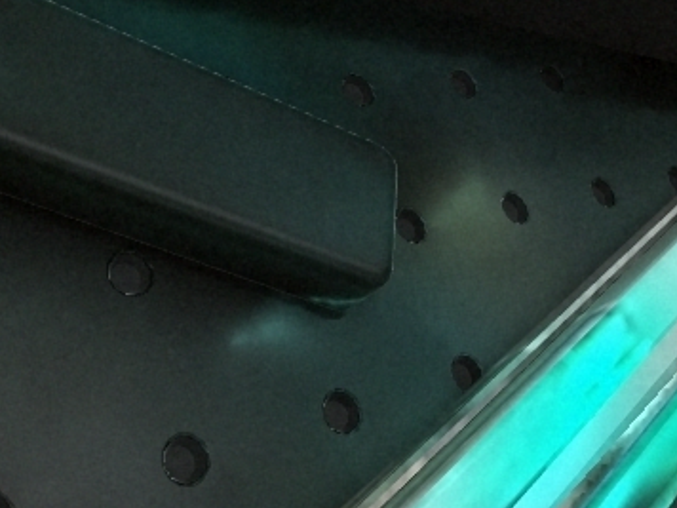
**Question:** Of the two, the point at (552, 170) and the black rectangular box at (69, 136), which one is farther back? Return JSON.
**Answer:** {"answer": "point at (552, 170)"}

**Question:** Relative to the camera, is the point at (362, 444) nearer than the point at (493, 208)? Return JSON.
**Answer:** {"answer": true}

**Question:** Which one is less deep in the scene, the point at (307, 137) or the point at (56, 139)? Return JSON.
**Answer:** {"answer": "point at (56, 139)"}

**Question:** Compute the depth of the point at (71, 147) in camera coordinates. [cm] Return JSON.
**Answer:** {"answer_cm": 12.5}

